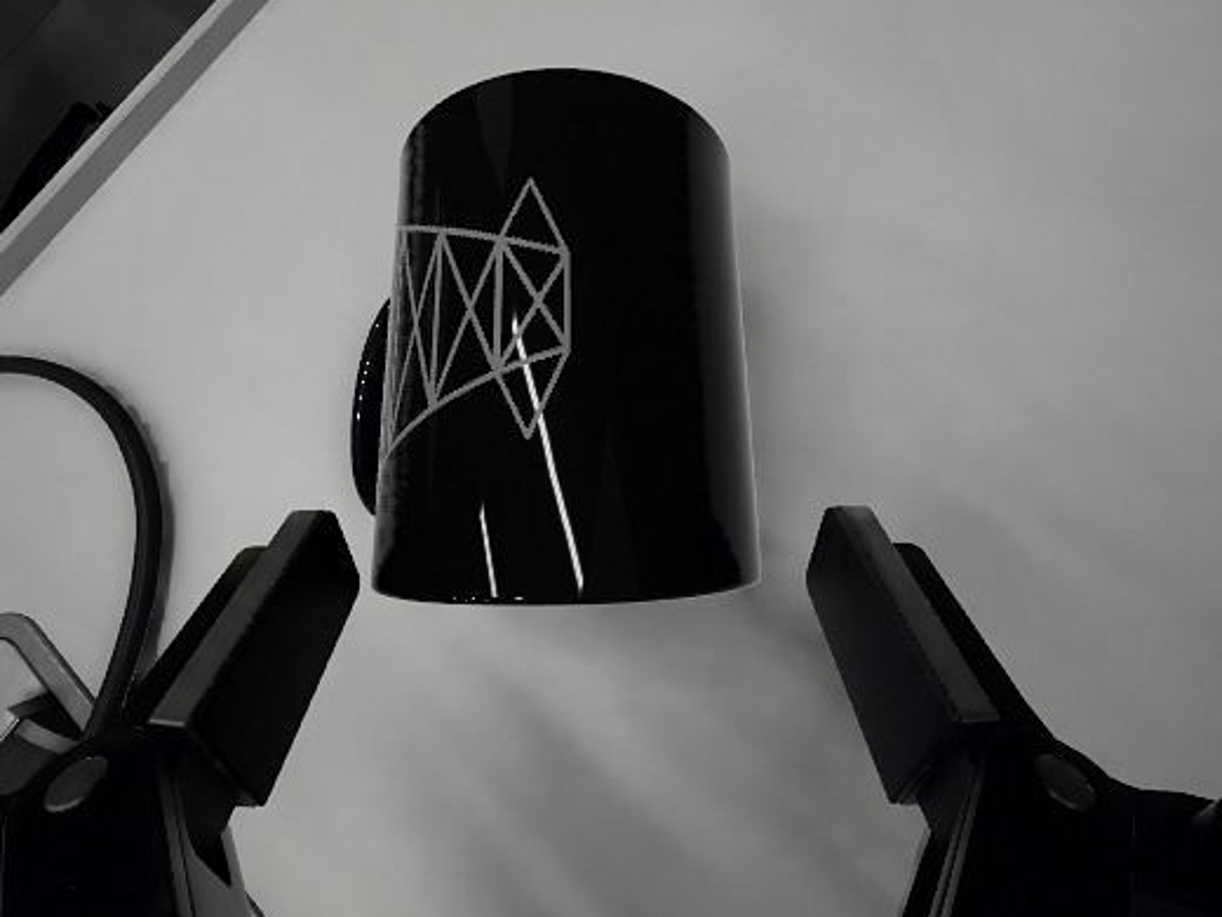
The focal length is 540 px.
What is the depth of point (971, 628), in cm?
7.6
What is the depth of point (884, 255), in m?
0.170
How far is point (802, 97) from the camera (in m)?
0.186
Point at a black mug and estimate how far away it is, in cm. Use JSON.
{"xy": [558, 417], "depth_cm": 8.7}
